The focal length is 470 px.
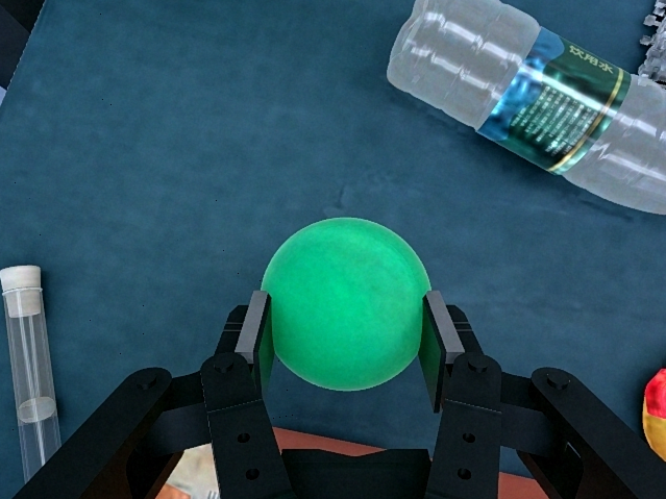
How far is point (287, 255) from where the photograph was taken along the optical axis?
0.516 feet

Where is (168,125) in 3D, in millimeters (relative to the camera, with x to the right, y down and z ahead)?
(-104, -78, 297)

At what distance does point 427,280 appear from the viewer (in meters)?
0.16

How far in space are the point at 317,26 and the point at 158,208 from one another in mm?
156

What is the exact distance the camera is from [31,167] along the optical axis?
0.957 feet

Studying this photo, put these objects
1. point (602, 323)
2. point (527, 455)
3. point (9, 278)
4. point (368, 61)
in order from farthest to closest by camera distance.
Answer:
1. point (368, 61)
2. point (602, 323)
3. point (9, 278)
4. point (527, 455)

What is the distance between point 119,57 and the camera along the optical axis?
30.3 cm

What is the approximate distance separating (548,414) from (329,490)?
0.184 ft

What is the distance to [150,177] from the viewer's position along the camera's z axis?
11.50 inches

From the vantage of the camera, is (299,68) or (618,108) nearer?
(618,108)

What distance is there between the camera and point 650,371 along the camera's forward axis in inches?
11.01

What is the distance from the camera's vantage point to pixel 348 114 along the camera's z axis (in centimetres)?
30.0

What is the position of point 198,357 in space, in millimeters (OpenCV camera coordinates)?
(-79, 64, 277)

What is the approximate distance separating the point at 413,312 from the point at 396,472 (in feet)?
0.21

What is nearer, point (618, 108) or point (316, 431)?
point (618, 108)

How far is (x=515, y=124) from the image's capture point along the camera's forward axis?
0.827 ft

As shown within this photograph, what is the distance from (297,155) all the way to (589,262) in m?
0.19
